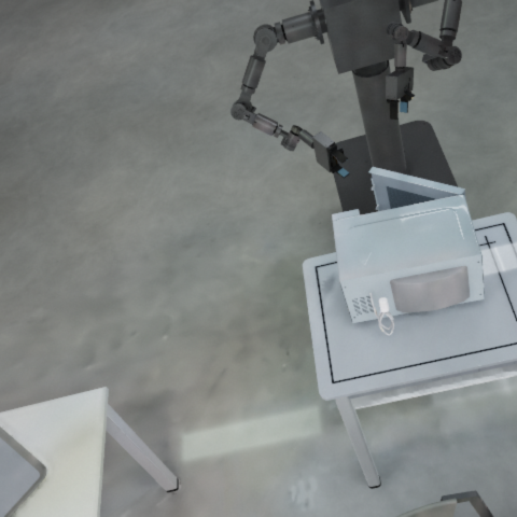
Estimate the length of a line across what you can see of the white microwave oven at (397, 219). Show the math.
True size: about 52.6 cm
Edges: (385, 169), (421, 311)
Size in pixels = sqrt((421 - 385)^2 + (311 - 169)^2) = 146 px
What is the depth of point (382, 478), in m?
2.832
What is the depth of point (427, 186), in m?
2.373
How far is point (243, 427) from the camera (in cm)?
312.5
